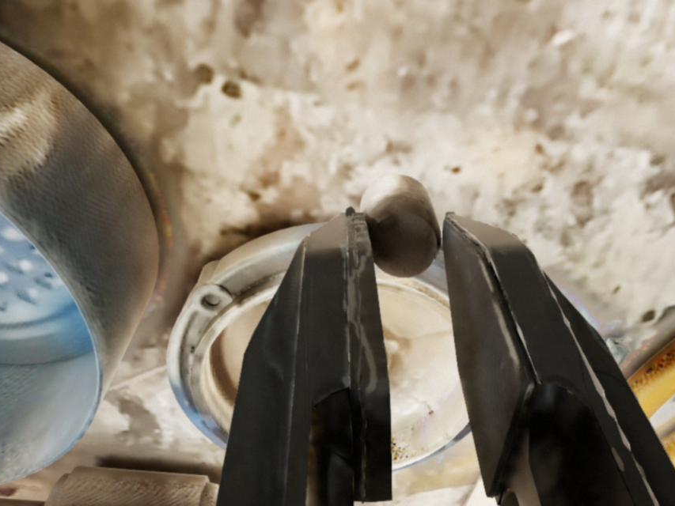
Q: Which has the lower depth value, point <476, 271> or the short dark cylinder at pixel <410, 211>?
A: Point <476, 271>.
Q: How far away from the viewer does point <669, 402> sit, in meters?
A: 0.198 m.
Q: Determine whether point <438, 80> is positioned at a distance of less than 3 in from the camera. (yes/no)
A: No.
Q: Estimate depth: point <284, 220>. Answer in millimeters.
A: 156 mm.
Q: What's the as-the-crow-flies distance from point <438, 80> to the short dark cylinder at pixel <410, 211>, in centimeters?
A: 5.5 cm.
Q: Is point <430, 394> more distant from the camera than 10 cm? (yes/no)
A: Yes.
